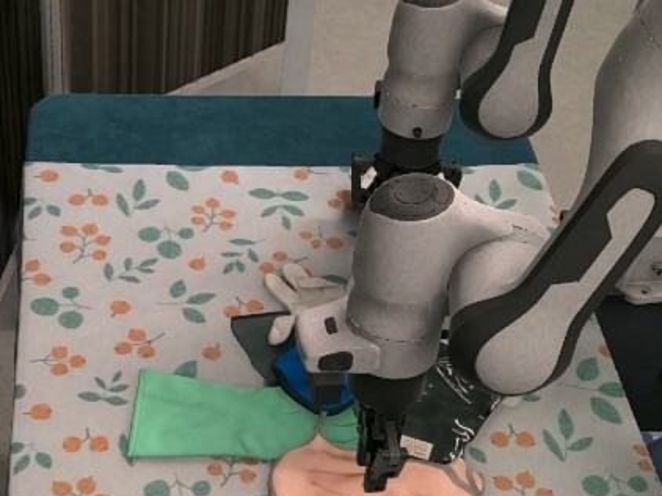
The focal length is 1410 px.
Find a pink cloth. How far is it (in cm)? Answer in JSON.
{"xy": [295, 479], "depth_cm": 149.4}
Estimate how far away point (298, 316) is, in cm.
130.1
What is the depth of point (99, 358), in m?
1.626
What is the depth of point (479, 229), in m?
1.197
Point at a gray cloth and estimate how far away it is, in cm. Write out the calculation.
Position in the image: (259, 327)
Endpoints: (241, 346), (290, 346)
Size in the image = 290 - 241 = 49 px
True size ~ 5.7 cm
Depth = focal length * true size / size in the image = 1410 * 5.7 / 49 = 164.0 cm
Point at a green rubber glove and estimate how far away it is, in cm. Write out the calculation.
Position in the image: (192, 426)
Endpoints: (133, 412), (312, 435)
Size in the image = sqrt((312 - 133)**2 + (435 - 412)**2) = 180 px
True size ~ 19.7 cm
Depth = focal length * true size / size in the image = 1410 * 19.7 / 180 = 154.3 cm
